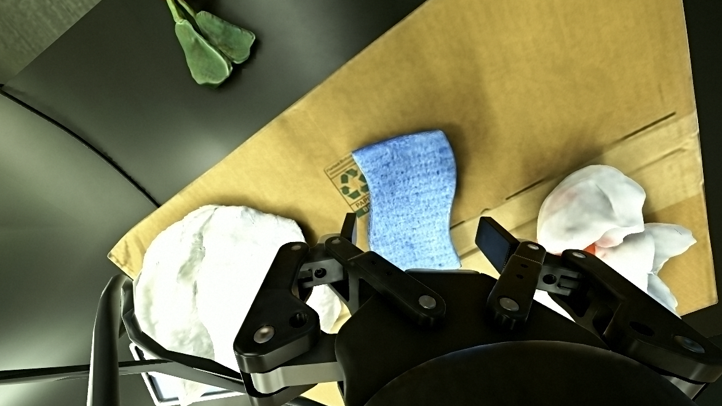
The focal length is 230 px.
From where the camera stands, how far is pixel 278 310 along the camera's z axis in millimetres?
76

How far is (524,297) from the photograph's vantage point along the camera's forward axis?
2.88 inches

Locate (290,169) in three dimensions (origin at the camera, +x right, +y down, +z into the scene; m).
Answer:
(-0.053, -0.026, 0.185)

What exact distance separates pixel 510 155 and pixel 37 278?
1011 millimetres

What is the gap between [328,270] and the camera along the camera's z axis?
11.5cm

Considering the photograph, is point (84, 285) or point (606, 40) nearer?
point (606, 40)

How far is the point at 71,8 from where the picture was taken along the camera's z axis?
1.06 meters

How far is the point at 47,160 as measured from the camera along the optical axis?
0.49 meters

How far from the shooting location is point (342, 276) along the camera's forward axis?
0.389ft

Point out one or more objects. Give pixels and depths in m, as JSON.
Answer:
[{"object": "blue sponge", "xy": [413, 170], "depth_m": 0.161}]

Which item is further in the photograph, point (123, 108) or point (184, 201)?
point (123, 108)

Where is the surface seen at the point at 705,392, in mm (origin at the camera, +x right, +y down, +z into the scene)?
(983, 540, 571)

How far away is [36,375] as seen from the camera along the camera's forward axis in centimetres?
9.7

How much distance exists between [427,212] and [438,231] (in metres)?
0.02

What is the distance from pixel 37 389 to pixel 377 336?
133.4cm

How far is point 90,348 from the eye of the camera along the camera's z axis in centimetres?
68.5

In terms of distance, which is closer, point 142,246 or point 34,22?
point 142,246

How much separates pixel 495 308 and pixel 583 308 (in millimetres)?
71
